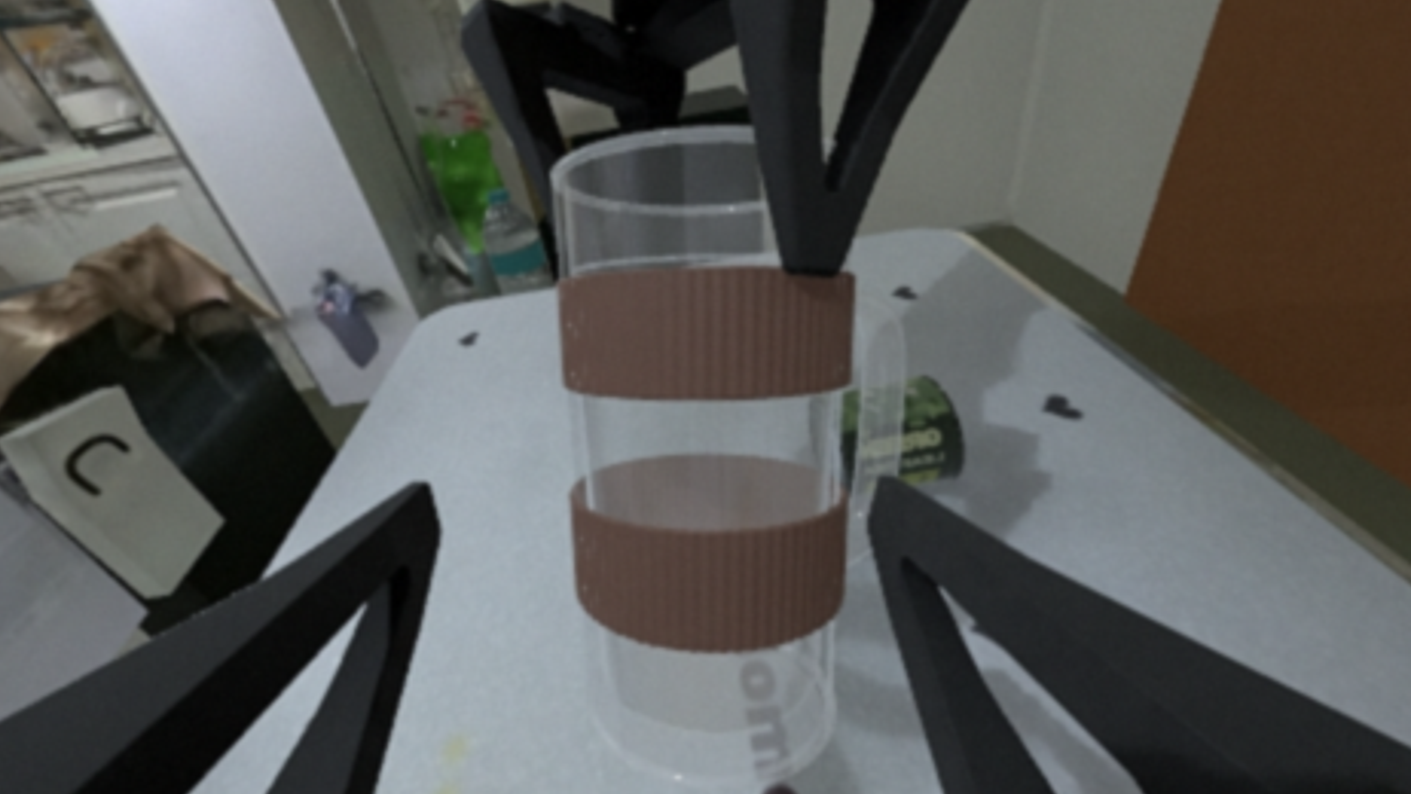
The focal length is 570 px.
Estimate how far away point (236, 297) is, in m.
1.118
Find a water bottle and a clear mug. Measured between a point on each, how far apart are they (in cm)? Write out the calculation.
Water bottle: at (505, 218), depth ≈ 163.0 cm
Clear mug: at (691, 477), depth ≈ 11.0 cm
Gap across the image ≈ 61.0 cm
Depth gap = 163.0 − 11.0 = 152.0 cm
Straight-line distance = √(gap across the image² + depth gap²) = √(61.0² + 152.0²) = 163.8 cm
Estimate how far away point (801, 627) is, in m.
0.114
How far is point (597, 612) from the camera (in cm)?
12.2
